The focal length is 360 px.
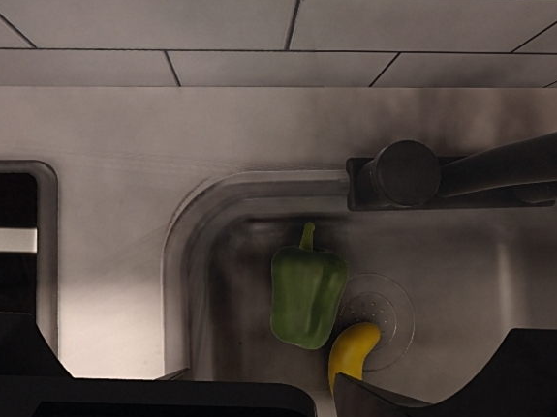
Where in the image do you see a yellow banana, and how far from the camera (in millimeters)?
(348, 356), 217 millimeters

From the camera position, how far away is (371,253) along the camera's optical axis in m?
0.24

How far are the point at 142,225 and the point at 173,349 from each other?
0.200 feet

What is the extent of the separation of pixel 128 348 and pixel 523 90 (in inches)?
9.74

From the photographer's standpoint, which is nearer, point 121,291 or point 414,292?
point 121,291

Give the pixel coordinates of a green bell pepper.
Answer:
(294, 318)

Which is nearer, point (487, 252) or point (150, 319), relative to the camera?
point (150, 319)

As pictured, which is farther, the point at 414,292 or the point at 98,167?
the point at 414,292

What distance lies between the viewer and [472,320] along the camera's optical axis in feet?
0.82

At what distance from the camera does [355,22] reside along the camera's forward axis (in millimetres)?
132

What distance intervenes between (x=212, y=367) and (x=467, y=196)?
6.89 inches

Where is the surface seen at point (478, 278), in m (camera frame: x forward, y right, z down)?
(0.252, 0.138, 0.049)

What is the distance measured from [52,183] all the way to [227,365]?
0.15m

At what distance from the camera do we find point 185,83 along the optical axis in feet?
0.58

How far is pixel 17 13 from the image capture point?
117 millimetres

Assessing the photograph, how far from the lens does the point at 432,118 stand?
19.4 centimetres

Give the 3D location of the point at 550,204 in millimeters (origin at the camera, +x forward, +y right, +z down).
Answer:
(191, 142, -2)

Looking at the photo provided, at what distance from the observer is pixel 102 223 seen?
6.76 inches

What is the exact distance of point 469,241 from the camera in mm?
253
